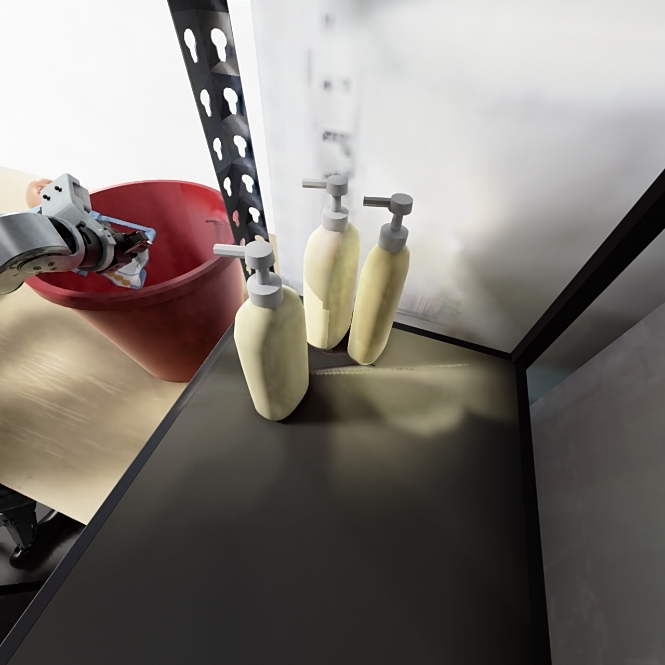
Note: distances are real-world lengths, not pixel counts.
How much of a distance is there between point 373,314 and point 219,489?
0.228 metres

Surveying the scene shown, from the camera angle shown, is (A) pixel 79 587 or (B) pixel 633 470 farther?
(B) pixel 633 470

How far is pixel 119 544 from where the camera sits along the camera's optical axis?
263mm

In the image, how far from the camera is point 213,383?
363mm

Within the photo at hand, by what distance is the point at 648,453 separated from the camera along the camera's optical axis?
30.1 centimetres

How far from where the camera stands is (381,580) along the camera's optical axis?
0.257 m

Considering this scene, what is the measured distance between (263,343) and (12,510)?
121.3 cm

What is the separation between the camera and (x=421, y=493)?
30.0cm

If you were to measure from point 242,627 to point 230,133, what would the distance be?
0.440m

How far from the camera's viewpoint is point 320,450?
1.052ft

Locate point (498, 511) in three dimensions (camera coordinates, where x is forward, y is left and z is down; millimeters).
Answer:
(293, -160, 173)

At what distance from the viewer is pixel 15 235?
0.945 ft

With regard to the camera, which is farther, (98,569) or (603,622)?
(603,622)

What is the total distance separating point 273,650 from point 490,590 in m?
0.181

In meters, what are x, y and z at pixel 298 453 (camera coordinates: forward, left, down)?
(0.317, 0.035, 0.127)

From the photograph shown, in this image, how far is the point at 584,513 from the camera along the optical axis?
1.160 feet

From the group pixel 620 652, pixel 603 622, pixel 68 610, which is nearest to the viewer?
pixel 68 610
